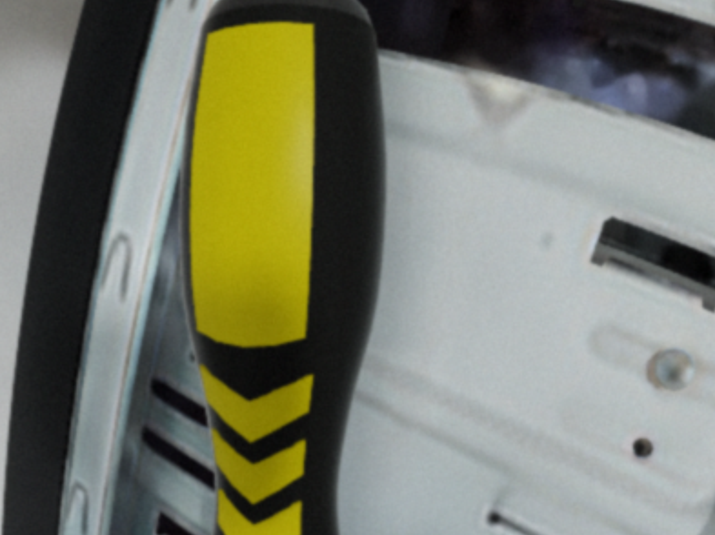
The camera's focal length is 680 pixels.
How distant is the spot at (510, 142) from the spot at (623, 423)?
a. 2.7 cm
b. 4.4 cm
b. 4.4 cm
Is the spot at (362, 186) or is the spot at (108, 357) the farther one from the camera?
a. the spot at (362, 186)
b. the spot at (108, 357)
b. the spot at (108, 357)
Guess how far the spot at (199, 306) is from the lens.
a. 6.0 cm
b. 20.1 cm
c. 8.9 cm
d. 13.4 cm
c. 8.9 cm
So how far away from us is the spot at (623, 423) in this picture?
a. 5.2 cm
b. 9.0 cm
b. 9.0 cm
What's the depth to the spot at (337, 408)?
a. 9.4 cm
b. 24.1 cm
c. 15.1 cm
a. 9.4 cm
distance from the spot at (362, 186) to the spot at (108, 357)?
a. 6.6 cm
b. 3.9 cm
a. 6.6 cm
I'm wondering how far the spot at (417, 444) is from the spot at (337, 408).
1.9 cm
